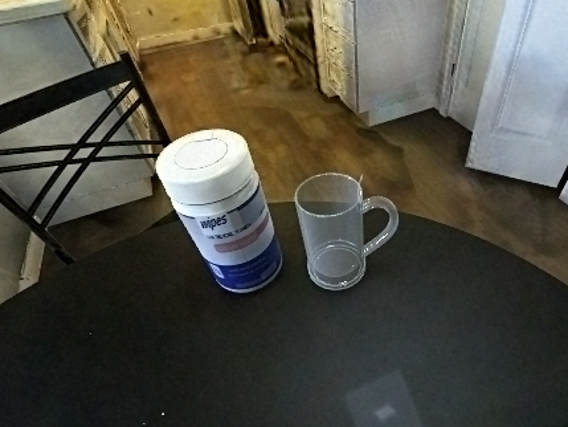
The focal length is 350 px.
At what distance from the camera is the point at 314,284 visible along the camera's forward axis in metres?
0.52

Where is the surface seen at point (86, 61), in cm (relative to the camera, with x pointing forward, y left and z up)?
(166.4, 79.1, 61.1)

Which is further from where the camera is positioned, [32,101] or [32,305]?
[32,101]

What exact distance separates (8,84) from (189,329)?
1.62m

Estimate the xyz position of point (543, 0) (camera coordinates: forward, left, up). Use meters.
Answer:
(1.216, -0.957, 0.776)

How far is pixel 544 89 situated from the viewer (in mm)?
1357

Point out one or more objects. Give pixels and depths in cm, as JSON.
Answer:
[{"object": "wipes canister", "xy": [225, 223], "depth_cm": 43.2}, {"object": "clear mug", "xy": [335, 199], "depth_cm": 49.2}, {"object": "black chair", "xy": [126, 68], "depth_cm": 101.9}]

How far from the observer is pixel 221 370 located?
1.466 feet

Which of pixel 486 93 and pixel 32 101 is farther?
pixel 486 93

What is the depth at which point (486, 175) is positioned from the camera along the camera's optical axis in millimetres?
1732

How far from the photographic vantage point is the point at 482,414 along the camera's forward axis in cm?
33.8

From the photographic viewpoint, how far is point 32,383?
492mm

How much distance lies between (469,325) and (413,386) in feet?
0.38

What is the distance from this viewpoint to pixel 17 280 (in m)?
1.64

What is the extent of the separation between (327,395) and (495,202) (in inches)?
61.91

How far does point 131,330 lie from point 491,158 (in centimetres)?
177.3

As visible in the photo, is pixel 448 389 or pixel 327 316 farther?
pixel 327 316

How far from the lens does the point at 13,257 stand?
1.68 m
